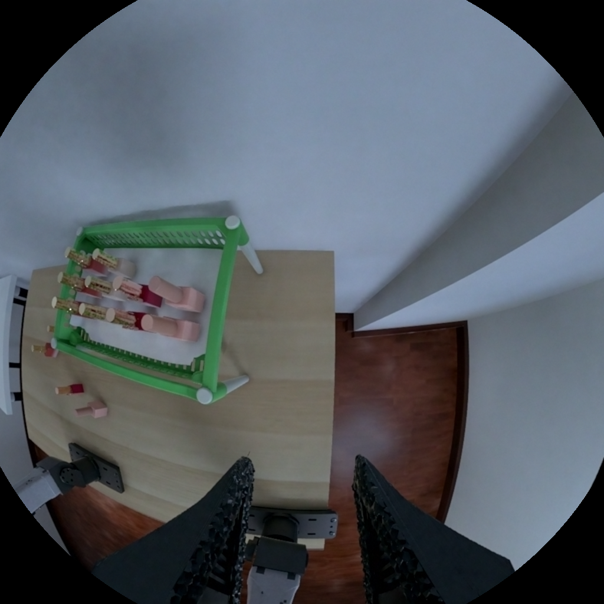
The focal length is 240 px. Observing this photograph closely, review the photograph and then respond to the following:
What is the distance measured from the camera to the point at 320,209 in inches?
11.19

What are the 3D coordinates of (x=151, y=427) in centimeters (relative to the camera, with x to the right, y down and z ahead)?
(-28.8, 24.1, 34.7)

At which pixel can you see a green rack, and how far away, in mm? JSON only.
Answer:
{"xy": [206, 377], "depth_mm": 210}

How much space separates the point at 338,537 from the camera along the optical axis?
34.00 inches

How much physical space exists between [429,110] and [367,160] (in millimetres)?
80

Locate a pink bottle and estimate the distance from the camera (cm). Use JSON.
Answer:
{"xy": [187, 327], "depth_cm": 23.3}

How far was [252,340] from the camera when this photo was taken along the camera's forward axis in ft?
1.247

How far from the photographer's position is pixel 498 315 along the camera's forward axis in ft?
2.586

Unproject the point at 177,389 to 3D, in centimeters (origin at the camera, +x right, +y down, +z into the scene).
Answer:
(-13.7, 9.7, 22.5)

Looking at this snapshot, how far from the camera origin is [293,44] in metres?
0.084

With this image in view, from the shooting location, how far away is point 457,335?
3.551 feet

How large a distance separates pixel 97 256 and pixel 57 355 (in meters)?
0.472

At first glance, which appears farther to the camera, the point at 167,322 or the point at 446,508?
the point at 446,508

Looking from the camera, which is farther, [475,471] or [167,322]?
[475,471]

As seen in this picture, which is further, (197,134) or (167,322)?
(167,322)

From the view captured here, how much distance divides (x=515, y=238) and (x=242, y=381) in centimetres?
38.4

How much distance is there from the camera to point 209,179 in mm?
222

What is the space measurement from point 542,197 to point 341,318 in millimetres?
951

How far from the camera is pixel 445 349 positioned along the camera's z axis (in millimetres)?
1081
